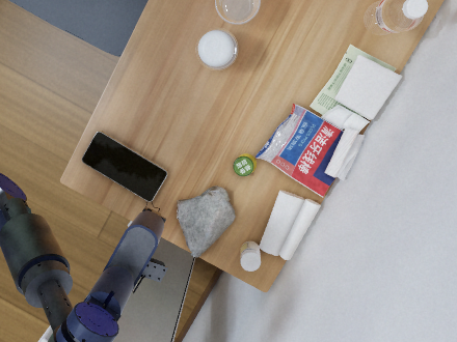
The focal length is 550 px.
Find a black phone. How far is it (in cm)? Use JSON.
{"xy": [102, 160], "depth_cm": 108.6}
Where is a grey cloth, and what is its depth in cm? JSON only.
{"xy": [193, 217], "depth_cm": 107.7}
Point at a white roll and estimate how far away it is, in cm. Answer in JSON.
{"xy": [306, 219], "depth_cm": 104.3}
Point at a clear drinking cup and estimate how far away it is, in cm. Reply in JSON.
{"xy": [235, 10], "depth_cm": 101.6}
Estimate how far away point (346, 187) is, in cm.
99.1
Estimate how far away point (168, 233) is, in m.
1.113
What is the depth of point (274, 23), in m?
1.024
